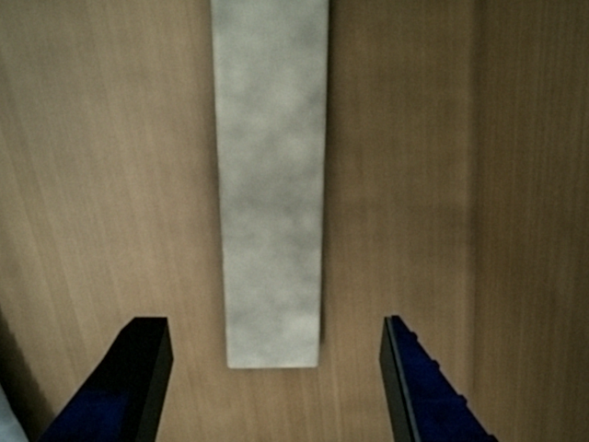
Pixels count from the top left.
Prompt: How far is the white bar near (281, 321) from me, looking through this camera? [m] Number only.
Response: 0.173

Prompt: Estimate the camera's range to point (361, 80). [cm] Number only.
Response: 15.8

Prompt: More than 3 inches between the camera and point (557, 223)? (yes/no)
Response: Yes

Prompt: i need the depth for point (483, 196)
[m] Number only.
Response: 0.167

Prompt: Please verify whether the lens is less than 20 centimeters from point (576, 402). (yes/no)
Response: Yes

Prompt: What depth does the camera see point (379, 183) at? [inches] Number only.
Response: 6.7

